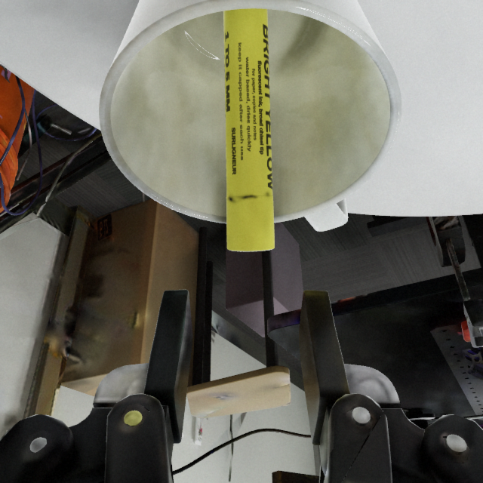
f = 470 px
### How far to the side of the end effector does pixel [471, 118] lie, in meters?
My estimate is 0.126 m to the right.

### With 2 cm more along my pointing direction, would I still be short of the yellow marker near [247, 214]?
yes

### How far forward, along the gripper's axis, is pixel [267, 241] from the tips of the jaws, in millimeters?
About 36 mm.

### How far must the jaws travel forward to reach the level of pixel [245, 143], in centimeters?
Approx. 5.3 cm.

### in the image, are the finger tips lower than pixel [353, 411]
No.

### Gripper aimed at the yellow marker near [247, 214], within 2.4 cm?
yes

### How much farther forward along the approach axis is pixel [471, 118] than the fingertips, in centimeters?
About 14.8 cm along the axis.

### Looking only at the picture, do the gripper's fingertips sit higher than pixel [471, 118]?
No.

